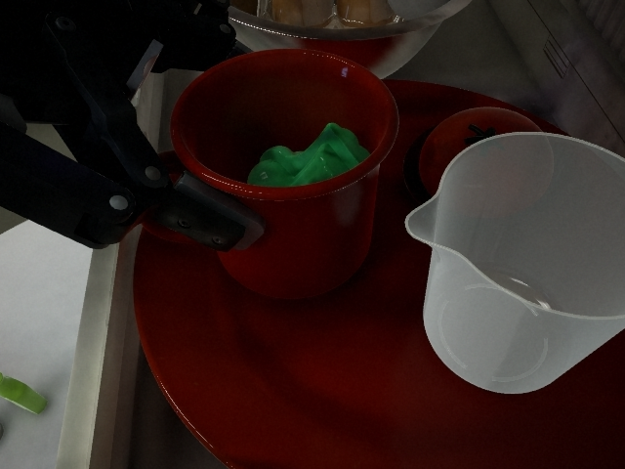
Operator: Depth-wise, pixel (279,51) or pixel (104,212): which comes first?
Robot: Pixel (104,212)
Operator: Pixel (510,416) is how far from the camera?
Robot: 8.3 inches
Operator: distance from pixel (104,212) to the translucent measuring jug @ (572,210)?
Robot: 7.1 inches
Operator: For this image, determine the depth of pixel (547,432).
Robot: 7.9 inches
Operator: How far back from the lens is pixel (260,391)?
Robot: 8.5 inches
